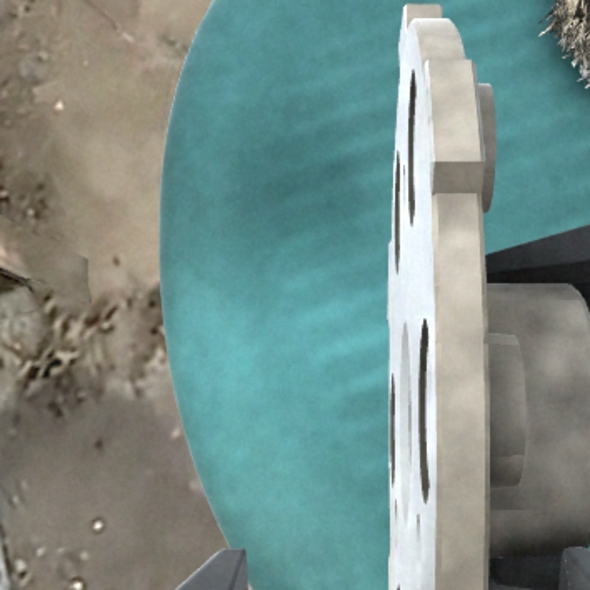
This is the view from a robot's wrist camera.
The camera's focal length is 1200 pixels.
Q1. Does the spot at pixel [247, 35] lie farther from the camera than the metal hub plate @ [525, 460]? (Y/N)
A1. Y

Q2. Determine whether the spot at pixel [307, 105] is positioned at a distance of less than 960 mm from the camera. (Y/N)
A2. Y

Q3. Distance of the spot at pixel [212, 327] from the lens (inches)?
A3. About 14.7 in.

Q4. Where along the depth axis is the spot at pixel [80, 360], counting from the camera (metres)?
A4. 0.783 m, roughly.

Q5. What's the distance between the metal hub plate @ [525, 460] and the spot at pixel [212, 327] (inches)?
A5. They're about 8.7 in apart.

